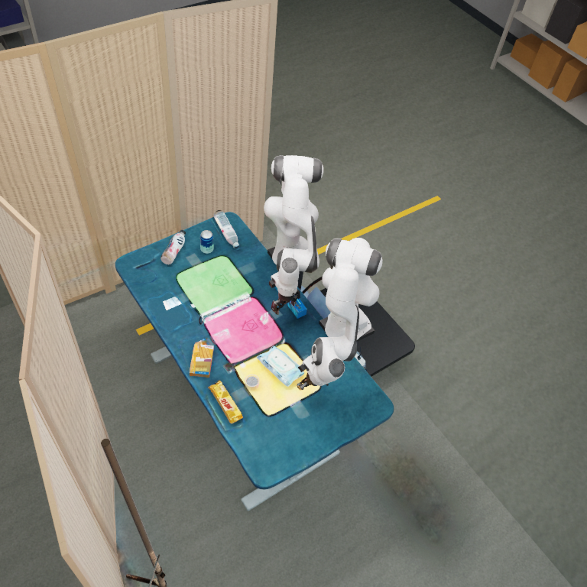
the depth at the yellow biscuit pack at x=228, y=403?

2.73 m

I want to know how far point x=56, y=429 is from the camera.

2.02 m

depth of point x=223, y=371

2.87 m

How far is the clear plastic water bottle at x=231, y=240 from where the picture was taken?

3.29 m

Camera-to-point x=369, y=270 range?

2.42 m

